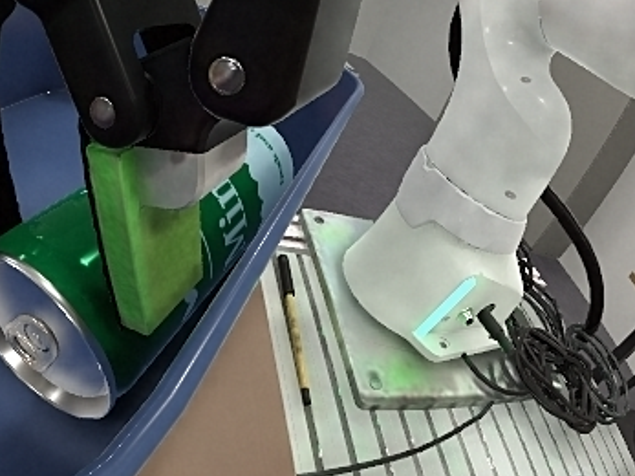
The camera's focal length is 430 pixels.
Question: What distance separates the thin rod at (288, 282) from the camera?
(a) 670 mm
(b) 1129 mm
(c) 397 mm
Answer: (c) 397 mm

Question: What distance separates point (240, 383) from the camera?
(a) 317 mm
(b) 70 mm
(c) 149 mm
(d) 674 mm
Answer: (c) 149 mm

Question: What distance separates point (92, 262) from the camera?
(a) 33 mm
(b) 134 mm
(c) 52 mm
(d) 84 mm
Answer: (d) 84 mm

Question: What distance separates point (99, 277) from the camera?
(a) 39 mm
(b) 83 mm
(c) 121 mm
(d) 57 mm
Answer: (b) 83 mm

Question: What distance separates point (160, 312) from the camera?
(a) 79 mm
(b) 38 mm
Answer: (a) 79 mm

